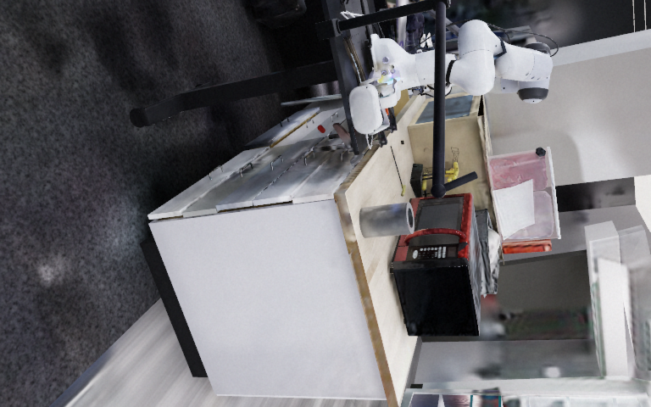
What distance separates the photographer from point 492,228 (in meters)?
2.470

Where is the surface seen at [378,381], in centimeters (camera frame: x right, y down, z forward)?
(18.7, 62.5, 180.8)

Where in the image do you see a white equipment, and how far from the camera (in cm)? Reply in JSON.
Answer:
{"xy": [370, 90], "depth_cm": 157.9}

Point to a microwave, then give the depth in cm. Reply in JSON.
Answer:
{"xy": [422, 284], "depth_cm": 182.4}

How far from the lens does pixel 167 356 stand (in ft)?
6.535

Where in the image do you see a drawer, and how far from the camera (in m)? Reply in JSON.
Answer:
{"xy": [275, 167], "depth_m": 2.029}

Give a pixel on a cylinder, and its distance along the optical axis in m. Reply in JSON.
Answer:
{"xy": [387, 214], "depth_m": 1.592}

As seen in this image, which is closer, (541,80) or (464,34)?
(464,34)

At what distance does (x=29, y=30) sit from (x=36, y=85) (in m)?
0.168

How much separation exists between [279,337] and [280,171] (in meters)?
0.612

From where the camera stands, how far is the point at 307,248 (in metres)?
1.683

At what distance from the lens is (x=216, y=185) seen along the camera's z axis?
201.2 centimetres

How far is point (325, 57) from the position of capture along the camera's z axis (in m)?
3.137

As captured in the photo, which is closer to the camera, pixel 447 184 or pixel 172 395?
pixel 447 184

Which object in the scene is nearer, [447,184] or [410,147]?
[447,184]

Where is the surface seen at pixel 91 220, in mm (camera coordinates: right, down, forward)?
(-785, 56, 1727)

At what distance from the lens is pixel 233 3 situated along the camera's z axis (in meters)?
2.814

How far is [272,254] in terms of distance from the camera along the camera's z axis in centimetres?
173.7

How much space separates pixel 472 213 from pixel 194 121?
4.224 feet

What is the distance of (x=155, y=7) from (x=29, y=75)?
774 mm

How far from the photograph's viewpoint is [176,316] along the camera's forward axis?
201.2 centimetres
